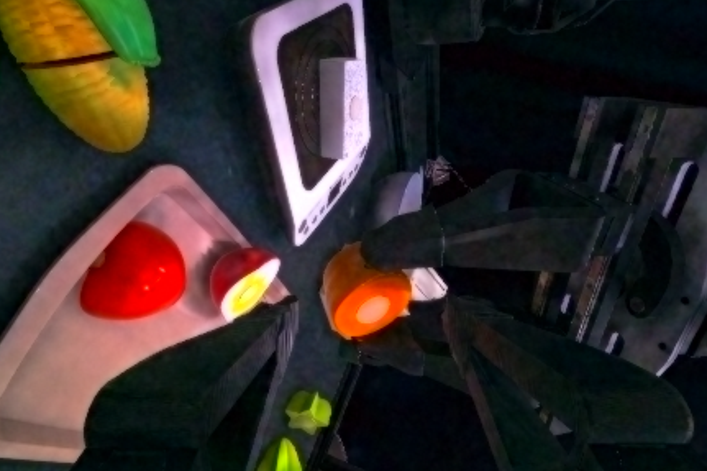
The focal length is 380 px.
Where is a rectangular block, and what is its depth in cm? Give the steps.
Pixel: (338, 76)
Edges: (342, 57), (342, 160)
Size in pixels = 160 - 57 = 103 px
True size ~ 7.3 cm
Depth = focal length * true size / size in pixels = 380 * 7.3 / 103 = 26.9 cm
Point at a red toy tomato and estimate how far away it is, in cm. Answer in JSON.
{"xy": [136, 281], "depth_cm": 18.3}
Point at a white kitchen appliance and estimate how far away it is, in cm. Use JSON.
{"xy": [286, 156], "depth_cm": 26.5}
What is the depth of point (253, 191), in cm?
29.6
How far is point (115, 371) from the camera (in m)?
0.21
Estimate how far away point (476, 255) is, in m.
0.13
